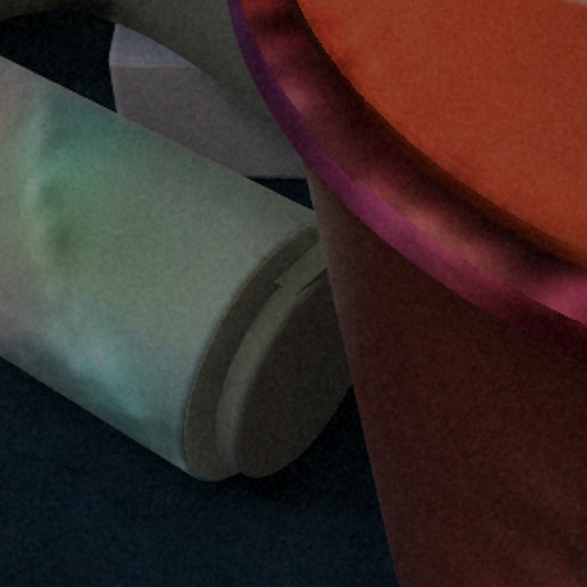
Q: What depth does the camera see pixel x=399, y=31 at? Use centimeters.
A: 11.9
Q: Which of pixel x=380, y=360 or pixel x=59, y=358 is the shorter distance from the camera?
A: pixel x=380, y=360
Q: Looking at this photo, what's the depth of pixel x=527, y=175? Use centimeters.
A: 10.7
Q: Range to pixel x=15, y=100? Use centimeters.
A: 23.2
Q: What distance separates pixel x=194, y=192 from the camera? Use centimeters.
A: 21.6
